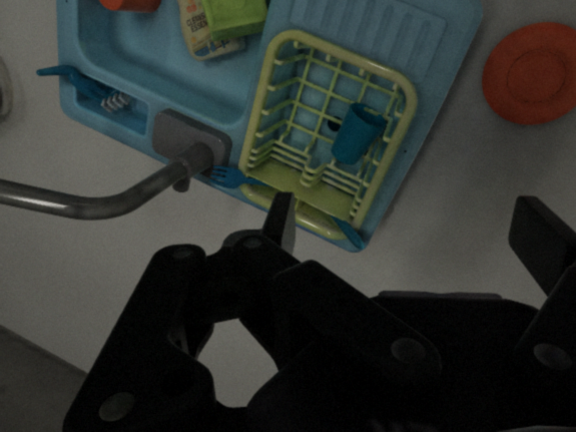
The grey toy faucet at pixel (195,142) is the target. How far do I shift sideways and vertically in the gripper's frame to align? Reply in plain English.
The in-plane displacement from the gripper axis to the grey toy faucet at pixel (195,142) amounts to 0.169 metres left and 0.047 metres down.
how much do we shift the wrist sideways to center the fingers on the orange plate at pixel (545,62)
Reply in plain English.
For the fingers to line up with the orange plate at pixel (545,62), the hand should shift 0.170 metres right.
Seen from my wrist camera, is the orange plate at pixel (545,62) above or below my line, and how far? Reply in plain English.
On the wrist cam picture, the orange plate at pixel (545,62) is away from where the fingers aim, vertically, by 0.031 metres up.
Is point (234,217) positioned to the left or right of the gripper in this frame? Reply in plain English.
Point (234,217) lies to the gripper's left.
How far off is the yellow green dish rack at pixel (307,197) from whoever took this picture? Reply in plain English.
In camera coordinates, the yellow green dish rack at pixel (307,197) has a depth of 0.417 metres.
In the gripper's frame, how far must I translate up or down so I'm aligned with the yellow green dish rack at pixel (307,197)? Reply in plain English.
The gripper's vertical error to the yellow green dish rack at pixel (307,197), expressed in its own frame, is 0.101 metres down.
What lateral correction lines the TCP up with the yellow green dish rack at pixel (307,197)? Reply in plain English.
In the left-right direction, the yellow green dish rack at pixel (307,197) is displaced from the claw by 0.056 metres left.
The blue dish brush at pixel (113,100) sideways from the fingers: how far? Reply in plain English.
Compared with the fingertips, the blue dish brush sits off to the side by 0.272 metres left.
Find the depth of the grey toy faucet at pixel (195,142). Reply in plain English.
In this image, the depth of the grey toy faucet is roughly 0.410 metres.
